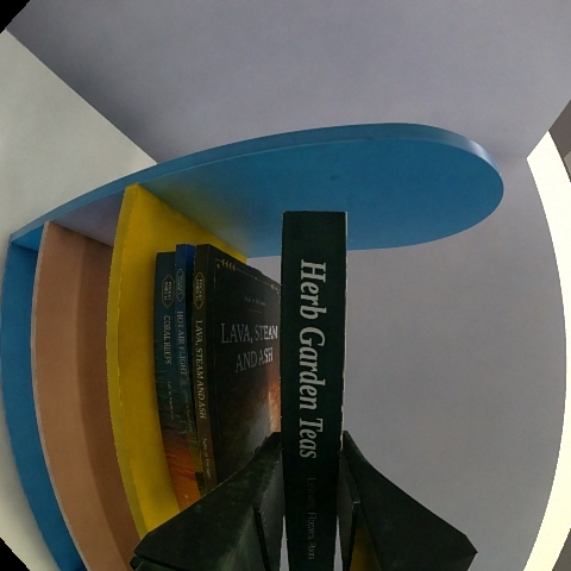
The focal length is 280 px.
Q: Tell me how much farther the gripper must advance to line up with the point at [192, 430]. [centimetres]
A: 4 centimetres from the fingertips.
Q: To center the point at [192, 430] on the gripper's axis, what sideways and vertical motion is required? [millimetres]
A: The gripper should go 79 millimetres left and 14 millimetres down.
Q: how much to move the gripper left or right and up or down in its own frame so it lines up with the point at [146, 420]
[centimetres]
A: Go 11 centimetres left and 1 centimetre down.
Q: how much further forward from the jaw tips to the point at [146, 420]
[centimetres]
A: Roughly 4 centimetres ahead of the tips.
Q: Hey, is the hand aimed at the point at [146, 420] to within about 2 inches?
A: no
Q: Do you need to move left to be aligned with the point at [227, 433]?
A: yes
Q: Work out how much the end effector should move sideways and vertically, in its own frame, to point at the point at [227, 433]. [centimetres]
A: To line the gripper up with the point at [227, 433] in its own frame, it should move 5 centimetres left and 1 centimetre down.
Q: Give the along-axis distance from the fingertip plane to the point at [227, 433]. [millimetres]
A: Something like 40 millimetres.
